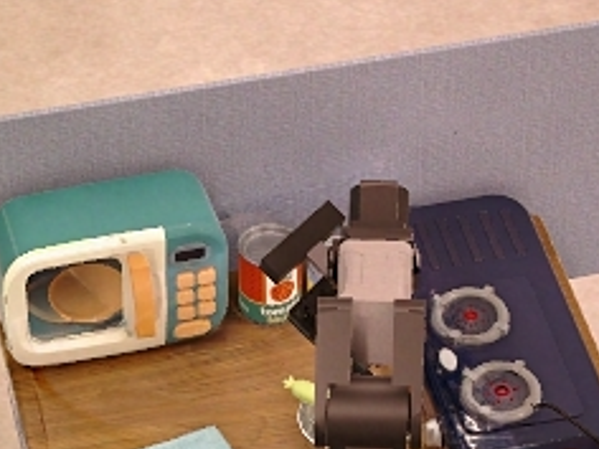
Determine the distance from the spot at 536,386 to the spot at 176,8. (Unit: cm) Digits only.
171
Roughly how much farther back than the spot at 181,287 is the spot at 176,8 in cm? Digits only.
151
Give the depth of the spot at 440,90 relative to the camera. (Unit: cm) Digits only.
313
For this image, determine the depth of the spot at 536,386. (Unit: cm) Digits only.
302
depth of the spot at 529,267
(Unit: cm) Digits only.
316
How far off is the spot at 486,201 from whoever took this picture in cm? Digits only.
323
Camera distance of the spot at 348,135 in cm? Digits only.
315
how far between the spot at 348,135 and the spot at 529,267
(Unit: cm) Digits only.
23
